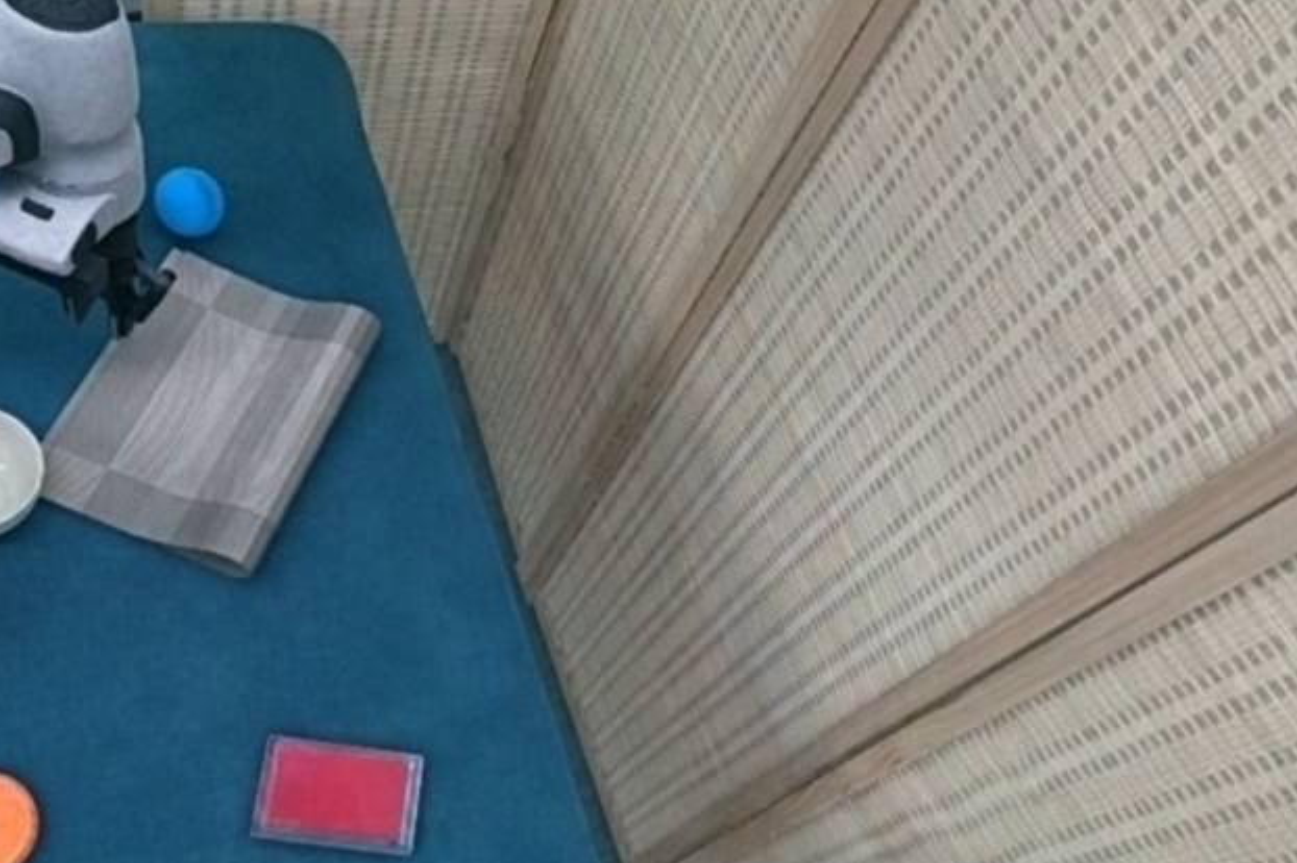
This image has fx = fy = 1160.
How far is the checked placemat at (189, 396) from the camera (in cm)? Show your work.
Actual size ~ 22.5 cm
Edges: (104, 351), (311, 460)
Size in pixels = sqrt((311 - 104)**2 + (460 - 351)**2) = 234 px
Depth = focal length * actual size / size in pixels = 1160 * 22.5 / 234 = 111.5 cm
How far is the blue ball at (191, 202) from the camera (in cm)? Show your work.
Actual size ~ 6.4 cm
Edges: (154, 202), (223, 202)
Size in pixels = 223 - 154 = 69 px
Depth = focal length * actual size / size in pixels = 1160 * 6.4 / 69 = 107.6 cm
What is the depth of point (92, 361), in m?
1.079
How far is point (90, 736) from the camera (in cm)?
94.3
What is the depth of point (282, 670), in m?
1.010
